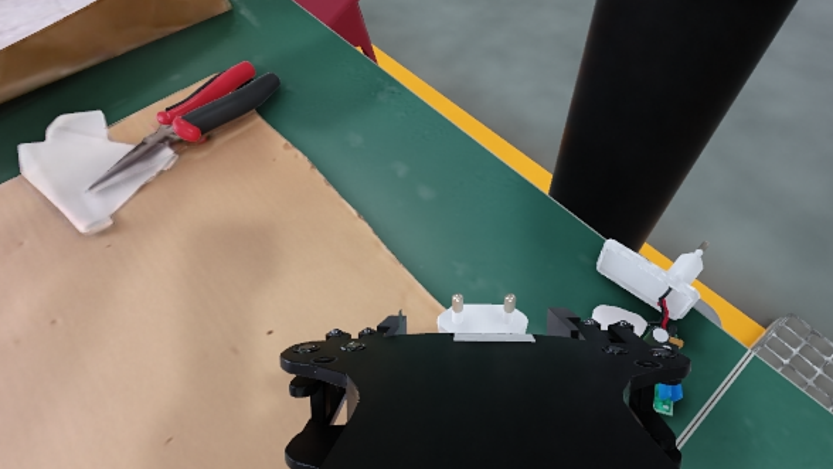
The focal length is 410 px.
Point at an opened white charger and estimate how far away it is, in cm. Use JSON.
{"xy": [615, 267], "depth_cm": 25.5}
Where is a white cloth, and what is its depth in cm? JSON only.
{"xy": [70, 162], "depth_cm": 30.7}
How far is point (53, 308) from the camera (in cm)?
25.0
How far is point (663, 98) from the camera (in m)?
0.301
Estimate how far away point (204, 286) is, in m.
0.257
